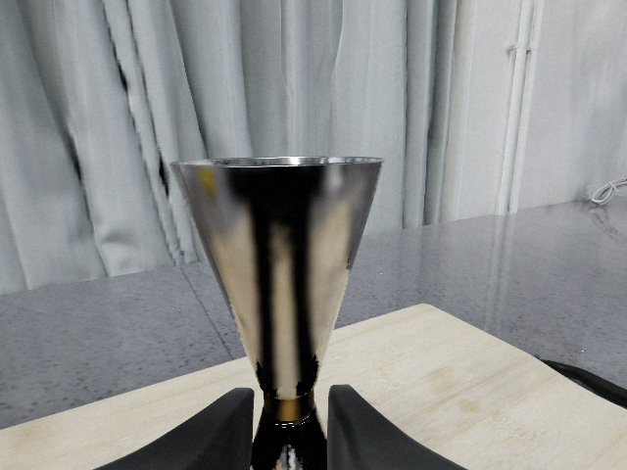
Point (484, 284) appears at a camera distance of 403 millimetres.
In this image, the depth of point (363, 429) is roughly 64 millimetres.
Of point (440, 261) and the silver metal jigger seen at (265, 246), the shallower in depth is the silver metal jigger seen at (265, 246).
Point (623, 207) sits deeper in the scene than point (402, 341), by 600 millimetres.
